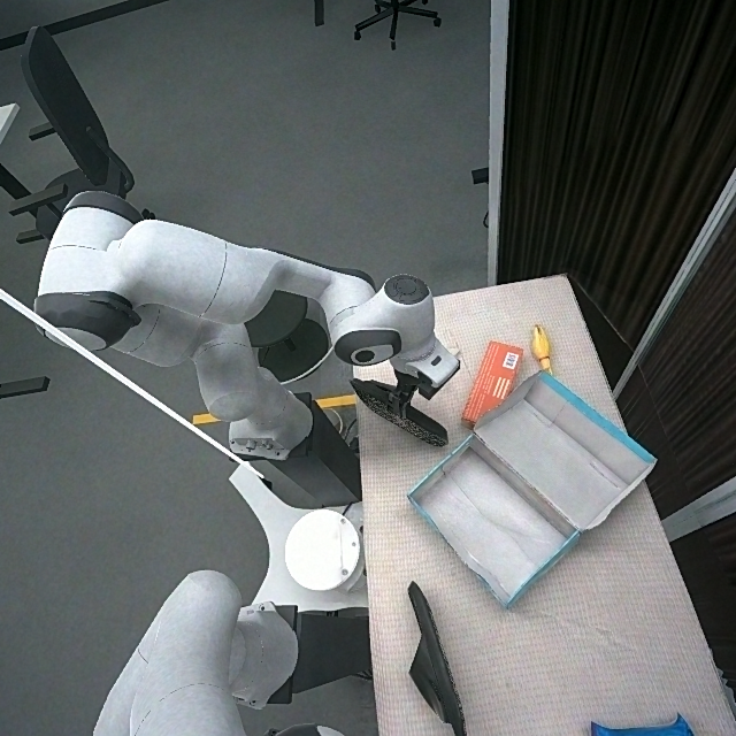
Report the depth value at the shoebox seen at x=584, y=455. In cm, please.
About 101.1 cm
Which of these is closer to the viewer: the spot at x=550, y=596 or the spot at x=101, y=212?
The spot at x=101, y=212
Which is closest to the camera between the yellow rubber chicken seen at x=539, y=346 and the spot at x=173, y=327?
The spot at x=173, y=327
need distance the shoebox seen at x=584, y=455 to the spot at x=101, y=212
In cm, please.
About 98.9 cm
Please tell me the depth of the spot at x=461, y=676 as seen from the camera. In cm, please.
About 88.0 cm
